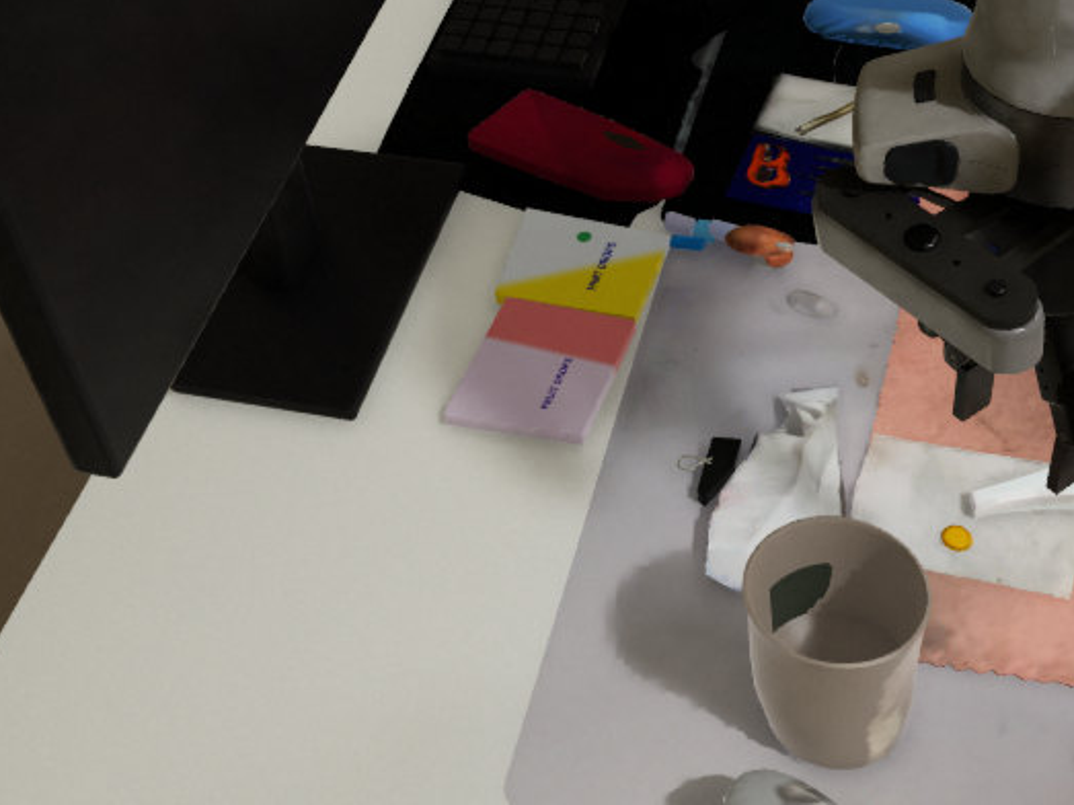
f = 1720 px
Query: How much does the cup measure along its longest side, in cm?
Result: 13.2 centimeters end to end.
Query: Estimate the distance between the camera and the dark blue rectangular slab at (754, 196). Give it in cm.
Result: The camera is 120.6 centimeters from the dark blue rectangular slab at (754, 196).
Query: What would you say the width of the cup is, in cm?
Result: Around 8.5 centimeters across.
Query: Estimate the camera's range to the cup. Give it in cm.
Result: The camera is 93.6 centimeters from the cup.
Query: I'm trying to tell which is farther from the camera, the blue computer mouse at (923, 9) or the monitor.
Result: The blue computer mouse is the more distant one.
